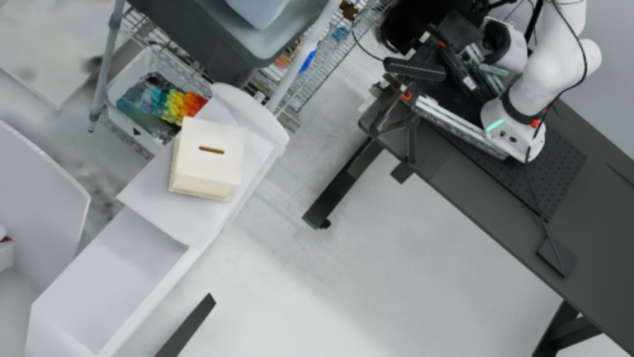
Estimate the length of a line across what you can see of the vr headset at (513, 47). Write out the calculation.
True size ≈ 12.3 cm
Endpoints: (489, 45), (527, 49)
Size in the image = √((527 - 489)² + (49 - 45)²) = 38 px
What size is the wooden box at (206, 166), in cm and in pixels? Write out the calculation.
True size ≈ 19.7 cm
Endpoints: (201, 196), (214, 122)
Size in the image = √((214 - 201)² + (196 - 122)²) = 75 px
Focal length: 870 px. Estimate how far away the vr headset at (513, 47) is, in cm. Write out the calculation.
Depth = focal length × true size / size in the image = 870 × 12.3 / 38 = 281.6 cm
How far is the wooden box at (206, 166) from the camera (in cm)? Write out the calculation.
Depth = focal length × true size / size in the image = 870 × 19.7 / 75 = 228.5 cm
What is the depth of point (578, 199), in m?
2.739
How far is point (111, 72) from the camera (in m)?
3.242
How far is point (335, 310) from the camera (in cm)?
316.0
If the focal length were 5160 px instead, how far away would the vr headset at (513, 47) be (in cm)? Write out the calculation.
Depth = focal length × true size / size in the image = 5160 × 12.3 / 38 = 1670.2 cm
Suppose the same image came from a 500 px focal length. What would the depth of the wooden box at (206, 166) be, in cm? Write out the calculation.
Depth = focal length × true size / size in the image = 500 × 19.7 / 75 = 131.3 cm
